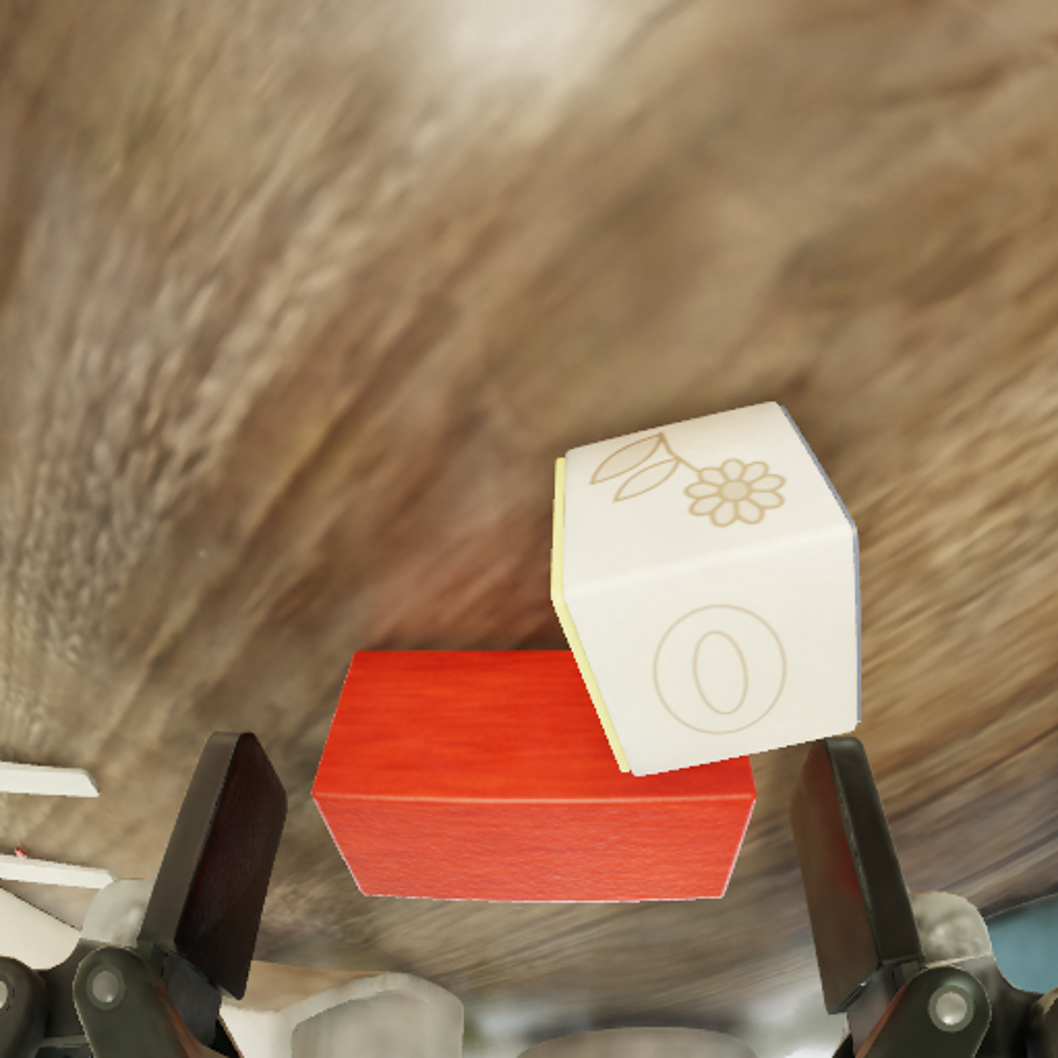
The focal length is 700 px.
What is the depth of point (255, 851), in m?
0.098
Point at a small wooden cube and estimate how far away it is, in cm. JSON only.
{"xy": [647, 570], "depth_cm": 6.4}
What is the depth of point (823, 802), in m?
0.096
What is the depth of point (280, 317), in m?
0.076
